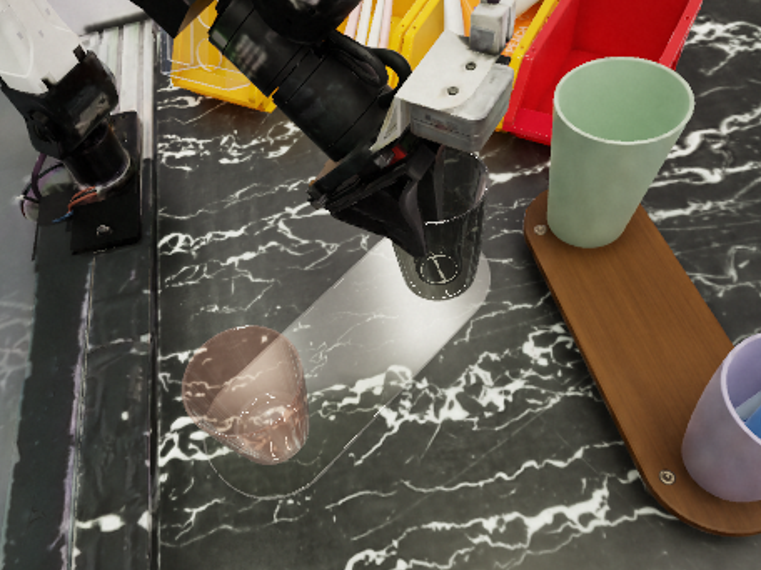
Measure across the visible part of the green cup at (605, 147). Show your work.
True span ≈ 8.4 cm
Edge pixels: (552, 116), (654, 176)
Span in pixels = √((654 - 552)² + (176 - 116)²) = 118 px
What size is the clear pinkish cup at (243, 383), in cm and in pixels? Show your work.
True span ≈ 10.1 cm
Edge pixels: (195, 351), (310, 427)
Span in pixels = √((310 - 195)² + (427 - 351)²) = 138 px
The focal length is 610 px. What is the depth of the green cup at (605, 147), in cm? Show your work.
Depth = focal length × true span / span in pixels = 610 × 8.4 / 118 = 43.4 cm
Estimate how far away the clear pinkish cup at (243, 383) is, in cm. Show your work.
Depth = focal length × true span / span in pixels = 610 × 10.1 / 138 = 44.6 cm
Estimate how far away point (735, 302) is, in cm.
49.3
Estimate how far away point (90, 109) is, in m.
0.566
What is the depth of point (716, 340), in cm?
44.8
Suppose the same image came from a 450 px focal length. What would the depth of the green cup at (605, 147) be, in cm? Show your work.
Depth = focal length × true span / span in pixels = 450 × 8.4 / 118 = 32.0 cm
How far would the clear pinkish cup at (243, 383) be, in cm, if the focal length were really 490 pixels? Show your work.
Depth = focal length × true span / span in pixels = 490 × 10.1 / 138 = 35.9 cm
